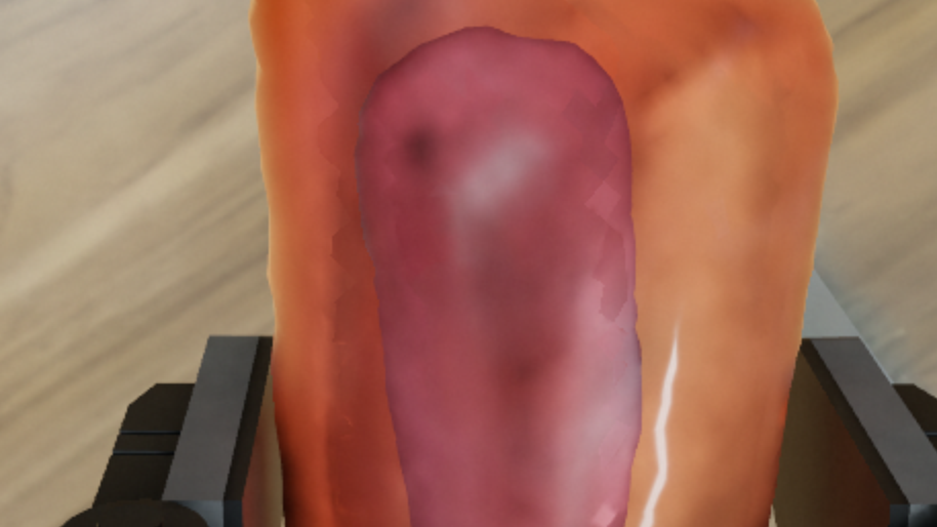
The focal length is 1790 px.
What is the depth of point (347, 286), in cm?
14.5
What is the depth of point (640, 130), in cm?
13.8
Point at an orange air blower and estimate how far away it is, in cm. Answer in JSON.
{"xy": [542, 93], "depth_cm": 13.5}
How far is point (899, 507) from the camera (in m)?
0.145
